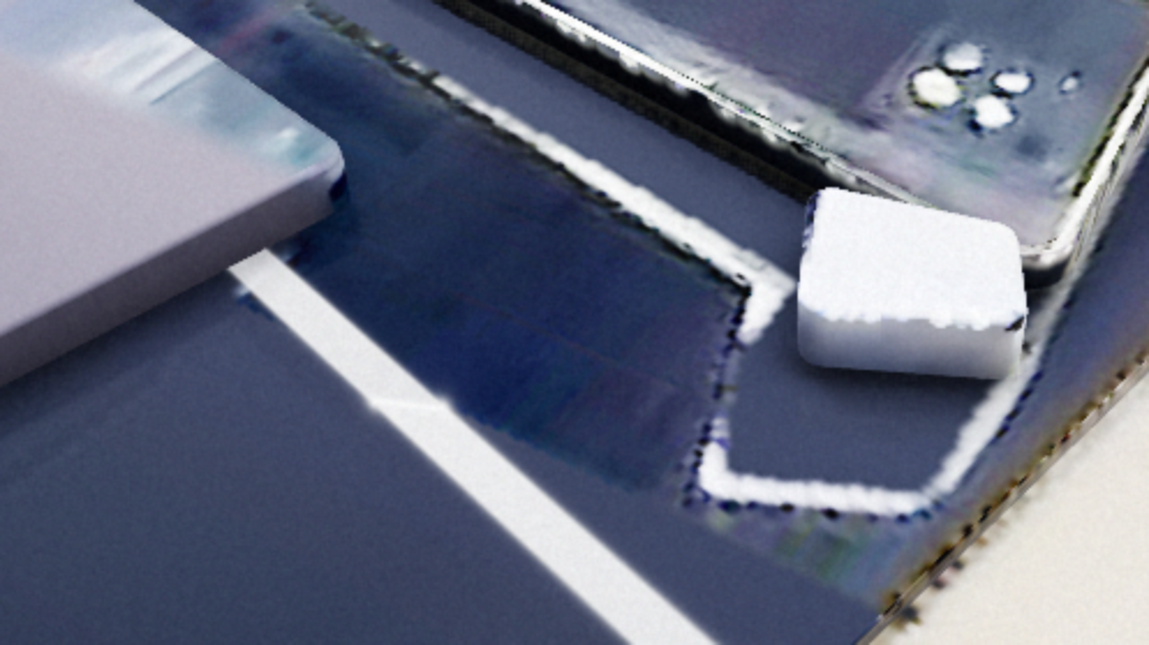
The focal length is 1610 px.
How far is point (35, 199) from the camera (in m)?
0.30
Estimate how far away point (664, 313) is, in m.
0.27
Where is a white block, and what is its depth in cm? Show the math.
Position in the image: (946, 283)
Edges: (800, 276), (1023, 293)
Size in pixels = √((1023 − 800)² + (293 − 276)²) = 224 px
Physical size ≈ 3.4 cm
Depth = focal length × physical size ÷ size in pixels = 1610 × 3.4 ÷ 224 = 24.4 cm
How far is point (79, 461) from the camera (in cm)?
27.0
